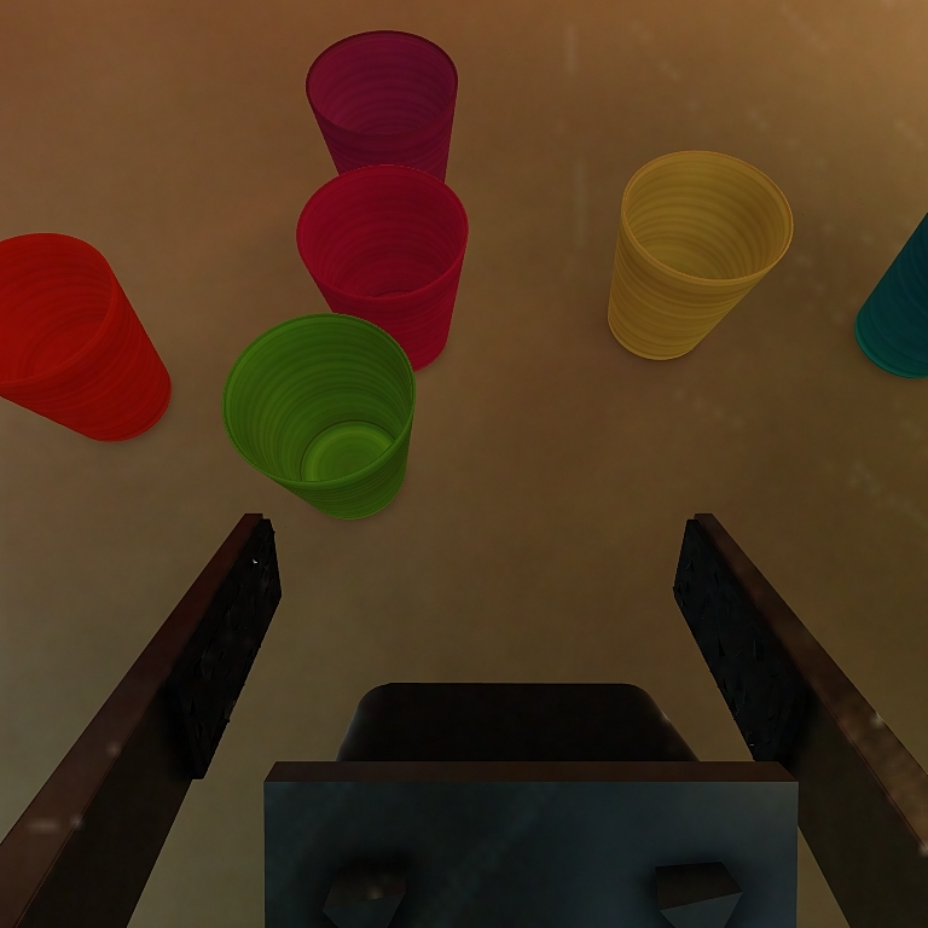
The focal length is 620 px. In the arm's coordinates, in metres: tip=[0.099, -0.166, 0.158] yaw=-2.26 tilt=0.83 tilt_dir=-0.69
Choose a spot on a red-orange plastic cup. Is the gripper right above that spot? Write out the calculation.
Red-orange plastic cup: pixel (108, 371)
Where the gripper would land: (470, 633)
Offset right in the picture ≈ -0.158 m
Offset up in the picture ≈ 0.103 m
Picture right, in the arm's axes = (cos(yaw), sin(yaw)) = (cos(-2.26), sin(-2.26)) = (-0.636, -0.772)
Picture up, in the arm's axes = (-sin(yaw), cos(yaw)) = (0.772, -0.636)
Move = offset right * picture right + offset up * picture up = -0.158 * (-0.636, -0.772) + 0.103 * (0.772, -0.636) = (0.180, 0.056) m
Goal = tip + move = (0.099, -0.166) + (0.180, 0.056) = (0.279, -0.110) m
Distance to move = sqrt(0.180^2 + 0.056^2) = 0.189 m
Lined up (within 0.02 m)? 0.189 >= 0.02, so no
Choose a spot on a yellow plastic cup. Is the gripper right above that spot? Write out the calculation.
Yellow plastic cup: pixel (701, 206)
Where the gripper would land: (470, 633)
Offset right in the picture ≈ 0.116 m
Offset up in the picture ≈ 0.203 m
Picture right, in the arm's axes = (cos(yaw), sin(yaw)) = (cos(-2.26), sin(-2.26)) = (-0.636, -0.772)
Picture up, in the arm's axes = (-sin(yaw), cos(yaw)) = (0.772, -0.636)
Move = offset right * picture right + offset up * picture up = 0.116 * (-0.636, -0.772) + 0.203 * (0.772, -0.636) = (0.083, -0.219) m
Goal = tip + move = (0.099, -0.166) + (0.083, -0.219) = (0.182, -0.385) m
Distance to move = sqrt(0.083^2 + (-0.219)^2) = 0.234 m
Lined up (within 0.02 m)? 0.234 >= 0.02, so no
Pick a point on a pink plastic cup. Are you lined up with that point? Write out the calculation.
Pink plastic cup: pixel (394, 270)
Where the gripper would land: (470, 633)
Offset right in the picture ≈ -0.041 m
Offset up in the picture ≈ 0.192 m
Picture right, in the arm's axes = (cos(yaw), sin(yaw)) = (cos(-2.26), sin(-2.26)) = (-0.636, -0.772)
Picture up, in the arm's axes = (-sin(yaw), cos(yaw)) = (0.772, -0.636)
Move = offset right * picture right + offset up * picture up = -0.041 * (-0.636, -0.772) + 0.192 * (0.772, -0.636) = (0.174, -0.090) m
Goal = tip + move = (0.099, -0.166) + (0.174, -0.090) = (0.273, -0.256) m
Distance to move = sqrt(0.174^2 + (-0.090)^2) = 0.196 m
Lined up (within 0.02 m)? 0.196 >= 0.02, so no
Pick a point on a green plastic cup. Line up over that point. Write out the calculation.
Green plastic cup: pixel (341, 442)
Where the gripper would land: (470, 633)
Offset right in the picture ≈ -0.067 m
Offset up in the picture ≈ 0.096 m
Picture right, in the arm's axes = (cos(yaw), sin(yaw)) = (cos(-2.26), sin(-2.26)) = (-0.636, -0.772)
Picture up, in the arm's axes = (-sin(yaw), cos(yaw)) = (0.772, -0.636)
Move = offset right * picture right + offset up * picture up = -0.067 * (-0.636, -0.772) + 0.096 * (0.772, -0.636) = (0.117, -0.009) m
Goal = tip + move = (0.099, -0.166) + (0.117, -0.009) = (0.216, -0.175) m
Distance to move = sqrt(0.117^2 + (-0.009)^2) = 0.117 m
Lined up already (within 0.02 m)? 0.117 >= 0.02, so no
